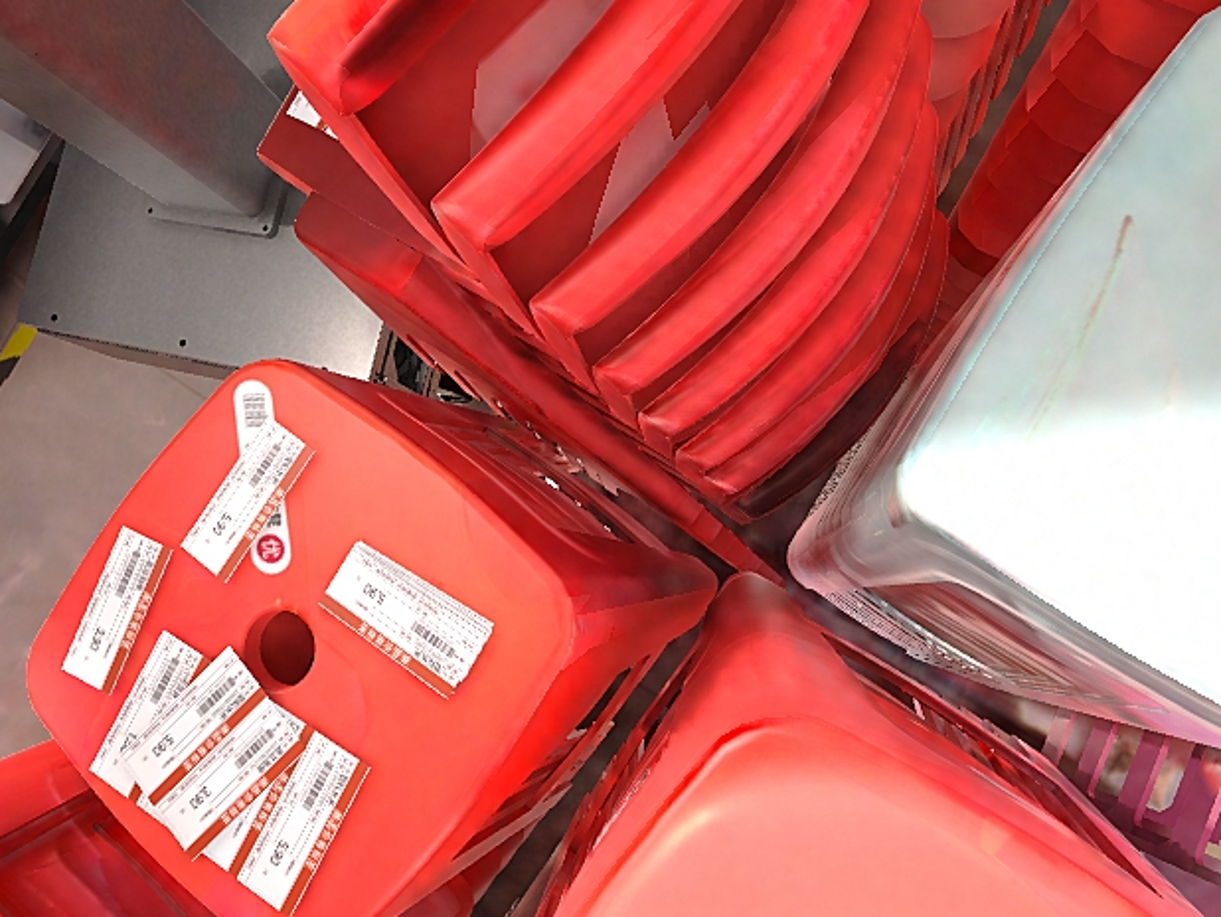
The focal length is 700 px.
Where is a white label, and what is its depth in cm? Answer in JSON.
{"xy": [263, 742], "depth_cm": 39.3}
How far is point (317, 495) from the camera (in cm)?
40.7
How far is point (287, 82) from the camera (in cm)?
88.7
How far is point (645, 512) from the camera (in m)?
1.176
